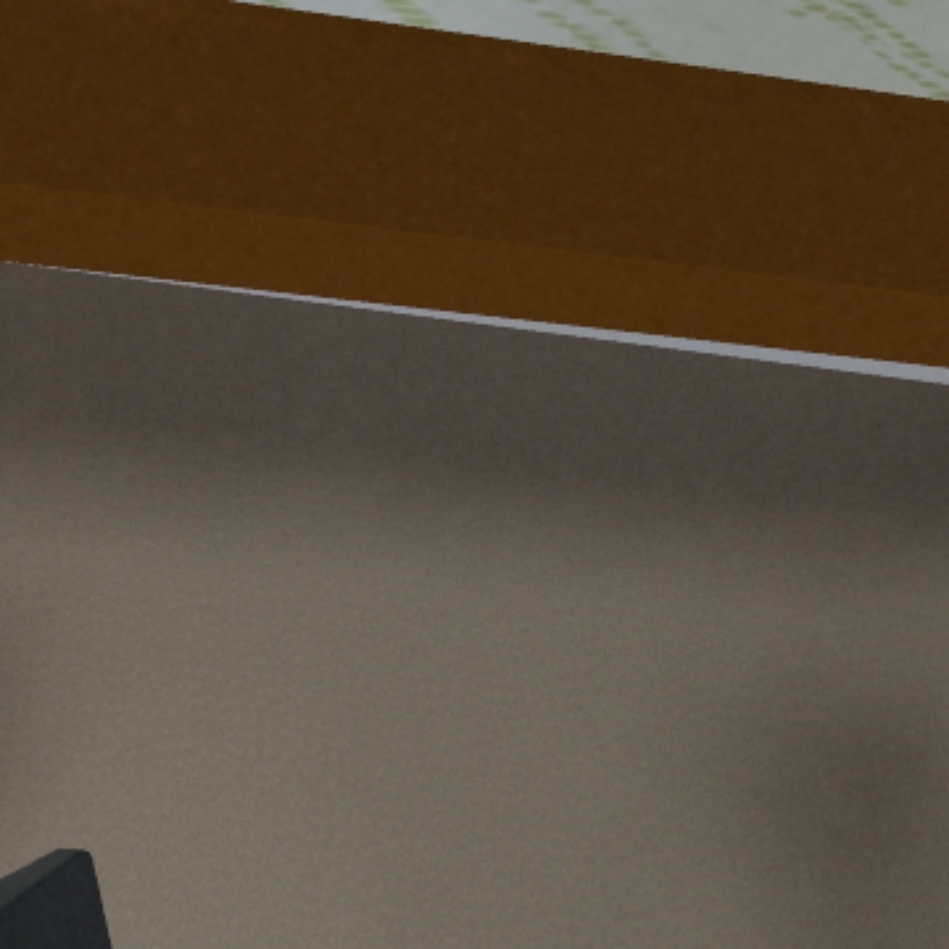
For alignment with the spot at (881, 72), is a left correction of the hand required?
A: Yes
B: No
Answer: B: No
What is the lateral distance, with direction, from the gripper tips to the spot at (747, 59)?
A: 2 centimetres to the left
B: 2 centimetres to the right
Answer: B: 2 centimetres to the right
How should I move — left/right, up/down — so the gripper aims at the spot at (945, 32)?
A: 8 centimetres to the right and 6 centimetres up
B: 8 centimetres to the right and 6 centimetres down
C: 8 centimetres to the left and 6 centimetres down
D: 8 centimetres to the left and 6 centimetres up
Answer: A: 8 centimetres to the right and 6 centimetres up
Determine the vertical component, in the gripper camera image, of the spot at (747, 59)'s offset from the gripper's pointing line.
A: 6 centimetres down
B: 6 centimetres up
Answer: B: 6 centimetres up
